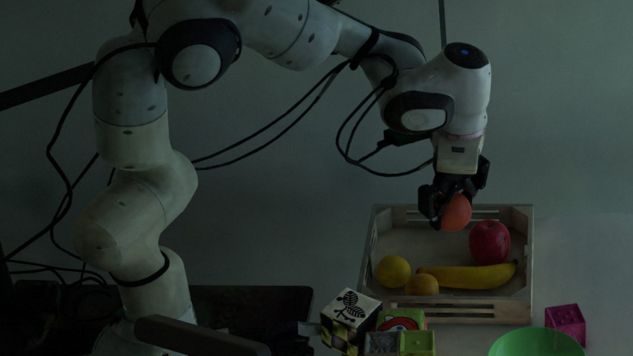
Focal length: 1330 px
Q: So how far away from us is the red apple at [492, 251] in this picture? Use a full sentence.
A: Seen from the camera, the red apple at [492, 251] lies at a depth of 237 cm.
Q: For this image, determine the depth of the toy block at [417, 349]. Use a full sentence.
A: In this image, the depth of the toy block at [417, 349] is roughly 208 cm.
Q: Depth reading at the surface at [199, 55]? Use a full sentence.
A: The surface at [199, 55] lies at roughly 181 cm from the camera.
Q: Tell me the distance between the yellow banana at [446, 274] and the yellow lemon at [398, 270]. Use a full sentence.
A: The yellow banana at [446, 274] and the yellow lemon at [398, 270] sit about 9 cm from each other.
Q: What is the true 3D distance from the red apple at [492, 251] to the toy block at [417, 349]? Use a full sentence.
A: The distance separating the red apple at [492, 251] and the toy block at [417, 349] is roughly 35 cm.
